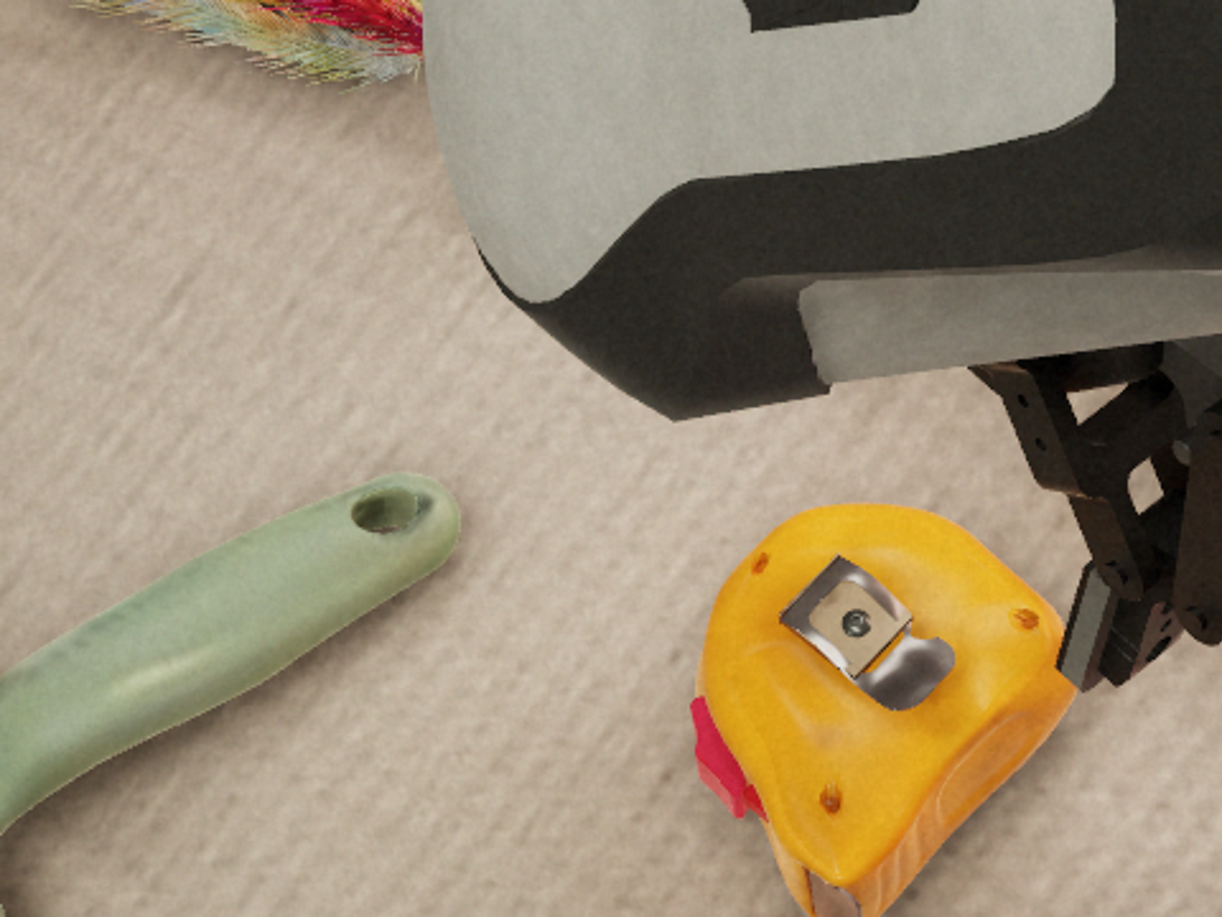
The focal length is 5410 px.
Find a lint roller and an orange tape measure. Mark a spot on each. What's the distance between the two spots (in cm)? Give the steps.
Lint roller: at (322, 584), depth ~ 108.3 cm
Orange tape measure: at (859, 711), depth ~ 105.0 cm
Gap in the image plane ~ 11.0 cm
Depth gap = 108.3 - 105.0 = 3.3 cm
Distance = sqrt(gap in the image plane**2 + depth gap**2) = sqrt(11.0**2 + 3.3**2) = 11.5 cm
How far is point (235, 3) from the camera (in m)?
1.158
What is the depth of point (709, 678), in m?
1.060
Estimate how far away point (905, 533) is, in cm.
106.6
